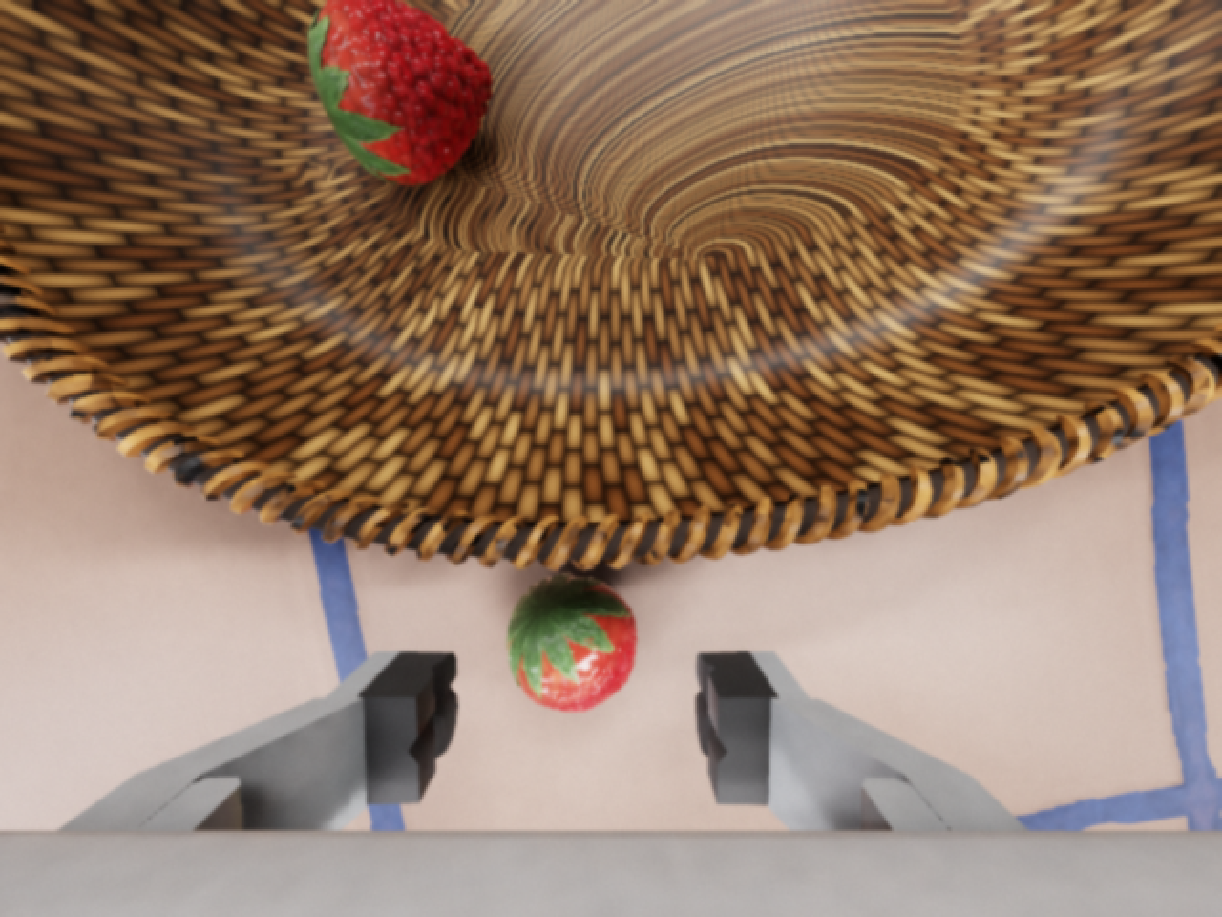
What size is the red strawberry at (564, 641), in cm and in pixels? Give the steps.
Physical size ≈ 3.0 cm
Endpoints: (508, 630), (635, 656)
Size in the image = √((635 - 508)² + (656 - 630)²) = 130 px
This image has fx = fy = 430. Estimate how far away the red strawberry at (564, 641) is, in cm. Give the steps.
Distance = focal length × physical size / size in the image = 430 × 3.0 / 130 = 9.9 cm
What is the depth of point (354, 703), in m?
0.065
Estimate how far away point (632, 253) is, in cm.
11.3
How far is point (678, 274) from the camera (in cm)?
11.4
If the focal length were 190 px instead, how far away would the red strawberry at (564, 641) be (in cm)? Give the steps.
Distance = focal length × physical size / size in the image = 190 × 3.0 / 130 = 4.4 cm
